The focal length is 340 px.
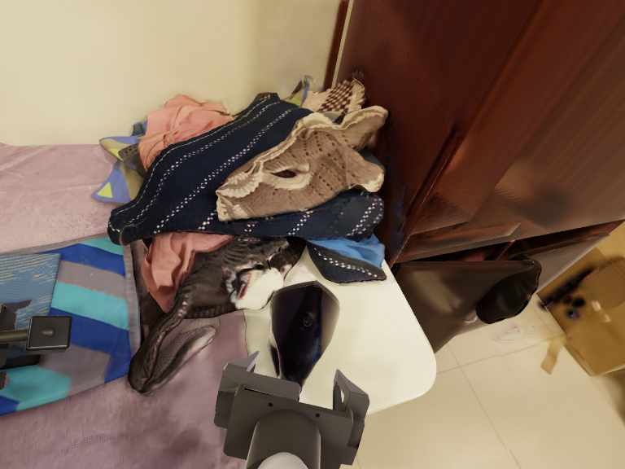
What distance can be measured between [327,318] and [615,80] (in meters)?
0.596

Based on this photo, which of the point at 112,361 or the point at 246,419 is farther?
the point at 112,361

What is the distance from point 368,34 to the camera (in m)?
0.725

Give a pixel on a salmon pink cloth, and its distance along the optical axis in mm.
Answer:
(182,246), 547 mm

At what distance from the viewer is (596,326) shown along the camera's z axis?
4.762ft

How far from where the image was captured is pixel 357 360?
1.940ft

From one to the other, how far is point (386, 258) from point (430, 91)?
0.364m

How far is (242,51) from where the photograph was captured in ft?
2.611

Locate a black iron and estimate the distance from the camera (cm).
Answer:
(290, 322), 40.1 cm

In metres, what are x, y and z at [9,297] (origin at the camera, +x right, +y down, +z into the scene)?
(-0.477, 0.099, 0.542)

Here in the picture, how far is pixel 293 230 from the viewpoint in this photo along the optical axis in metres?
0.612

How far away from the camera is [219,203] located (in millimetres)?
558

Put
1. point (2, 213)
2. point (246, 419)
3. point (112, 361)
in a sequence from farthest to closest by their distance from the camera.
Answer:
point (2, 213) > point (112, 361) > point (246, 419)

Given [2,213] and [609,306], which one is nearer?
[2,213]

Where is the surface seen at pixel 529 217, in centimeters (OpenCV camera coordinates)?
(53.0, -4.1, 84.0)

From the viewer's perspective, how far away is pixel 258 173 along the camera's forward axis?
1.963ft

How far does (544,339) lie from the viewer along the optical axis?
154.7 cm

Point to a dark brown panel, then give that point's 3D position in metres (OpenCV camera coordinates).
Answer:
(481, 234), at (0.401, 0.001, 0.816)

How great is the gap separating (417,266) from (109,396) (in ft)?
2.119

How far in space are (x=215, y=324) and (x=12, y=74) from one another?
0.673 m
